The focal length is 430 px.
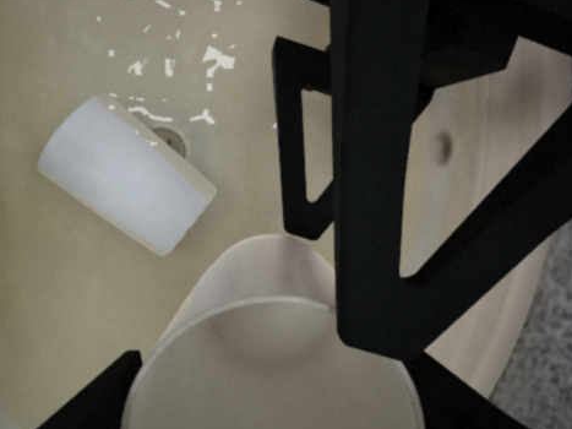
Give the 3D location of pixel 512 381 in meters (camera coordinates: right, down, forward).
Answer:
(0.132, 0.097, 0.256)

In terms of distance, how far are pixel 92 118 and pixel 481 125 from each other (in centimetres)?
21.8

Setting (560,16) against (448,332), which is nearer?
(560,16)

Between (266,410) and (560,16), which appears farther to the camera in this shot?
(266,410)

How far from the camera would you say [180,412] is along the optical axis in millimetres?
124

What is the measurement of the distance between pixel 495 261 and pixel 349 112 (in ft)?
0.117

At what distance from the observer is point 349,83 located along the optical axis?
2.42 inches

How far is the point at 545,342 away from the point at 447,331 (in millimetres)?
59

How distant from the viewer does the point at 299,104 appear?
0.173m

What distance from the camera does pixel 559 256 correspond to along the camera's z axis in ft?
0.817

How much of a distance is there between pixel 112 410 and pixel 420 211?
236mm

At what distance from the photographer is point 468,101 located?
9.79 inches

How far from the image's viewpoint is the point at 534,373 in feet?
0.843

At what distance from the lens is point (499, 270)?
74 millimetres

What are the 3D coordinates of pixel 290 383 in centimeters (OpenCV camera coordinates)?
(0.2, 6.6, 16.9)

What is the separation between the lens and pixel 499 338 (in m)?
0.240

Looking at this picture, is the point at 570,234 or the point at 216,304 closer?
the point at 216,304
